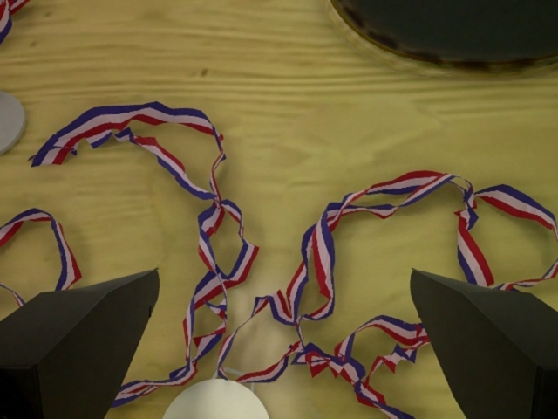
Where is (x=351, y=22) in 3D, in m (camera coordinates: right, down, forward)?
(0.035, -0.091, 0.224)

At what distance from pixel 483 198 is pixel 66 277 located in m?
0.169

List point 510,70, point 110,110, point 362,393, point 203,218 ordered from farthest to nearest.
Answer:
point 510,70 > point 110,110 > point 203,218 > point 362,393

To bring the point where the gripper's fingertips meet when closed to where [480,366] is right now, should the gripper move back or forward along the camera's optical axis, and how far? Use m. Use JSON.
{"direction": "back", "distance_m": 0.046}

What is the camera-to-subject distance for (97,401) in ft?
0.250

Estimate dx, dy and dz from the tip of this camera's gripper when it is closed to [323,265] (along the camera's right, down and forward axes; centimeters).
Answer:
(1.5, 0.4, 4.7)

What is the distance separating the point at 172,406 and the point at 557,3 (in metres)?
0.248

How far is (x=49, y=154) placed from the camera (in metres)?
0.202

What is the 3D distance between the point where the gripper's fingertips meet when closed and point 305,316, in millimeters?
48

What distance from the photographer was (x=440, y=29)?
22.0cm

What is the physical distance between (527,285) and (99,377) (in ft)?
0.496

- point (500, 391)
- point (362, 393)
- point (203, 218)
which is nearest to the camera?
point (500, 391)

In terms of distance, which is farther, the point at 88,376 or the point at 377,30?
the point at 377,30

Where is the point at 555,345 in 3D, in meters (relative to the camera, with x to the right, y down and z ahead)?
(0.037, 0.018, 0.062)

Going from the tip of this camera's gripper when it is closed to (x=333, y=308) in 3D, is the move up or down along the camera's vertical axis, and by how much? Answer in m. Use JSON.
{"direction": "down", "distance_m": 0.020}

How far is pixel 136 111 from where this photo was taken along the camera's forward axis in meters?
0.203

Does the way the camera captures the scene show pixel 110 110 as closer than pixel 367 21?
Yes

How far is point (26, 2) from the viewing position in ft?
0.802

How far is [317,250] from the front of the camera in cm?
16.8

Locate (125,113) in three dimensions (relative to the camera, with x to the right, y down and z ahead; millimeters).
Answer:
(-66, -41, 200)

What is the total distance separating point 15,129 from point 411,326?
0.190 meters

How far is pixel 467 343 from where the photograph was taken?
7.9 centimetres

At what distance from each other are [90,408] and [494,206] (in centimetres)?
17.0

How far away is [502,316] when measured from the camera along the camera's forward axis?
0.236 ft

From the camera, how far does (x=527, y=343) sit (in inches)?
2.48

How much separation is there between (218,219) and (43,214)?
0.230 ft

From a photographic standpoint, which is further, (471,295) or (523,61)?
(523,61)
